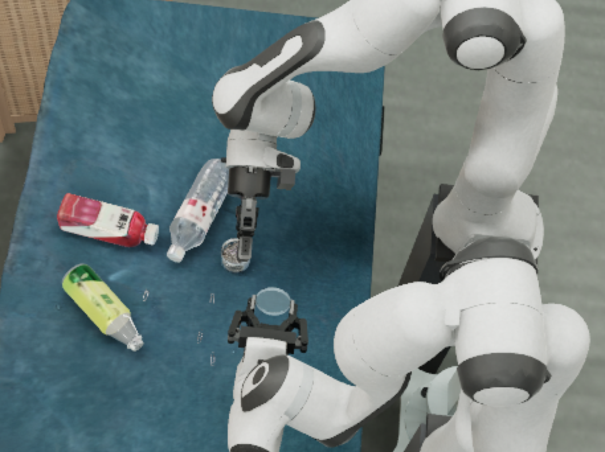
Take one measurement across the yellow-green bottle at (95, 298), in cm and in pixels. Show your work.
Actual size ≈ 19.9 cm
Endpoints: (69, 269), (140, 348)
Size in pixels = √((140 − 69)² + (348 − 269)²) = 106 px
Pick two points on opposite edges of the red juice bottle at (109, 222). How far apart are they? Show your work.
Actual size ≈ 17.1 cm
Endpoints: (59, 210), (145, 232)
Size in pixels = √((145 − 59)² + (232 − 210)²) = 89 px
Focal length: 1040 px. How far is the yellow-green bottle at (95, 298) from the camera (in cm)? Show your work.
Distance from the camera = focal length × actual size ÷ size in pixels = 1040 × 19.9 ÷ 106 = 195.2 cm
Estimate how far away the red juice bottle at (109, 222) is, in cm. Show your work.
Distance from the camera = focal length × actual size ÷ size in pixels = 1040 × 17.1 ÷ 89 = 199.8 cm
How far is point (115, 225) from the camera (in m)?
1.997
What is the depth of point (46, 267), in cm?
202.3
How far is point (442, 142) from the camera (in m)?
3.066
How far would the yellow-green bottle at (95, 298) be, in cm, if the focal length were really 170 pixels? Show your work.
Distance from the camera = focal length × actual size ÷ size in pixels = 170 × 19.9 ÷ 106 = 31.9 cm
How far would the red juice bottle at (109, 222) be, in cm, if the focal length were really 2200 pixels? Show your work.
Distance from the camera = focal length × actual size ÷ size in pixels = 2200 × 17.1 ÷ 89 = 422.7 cm
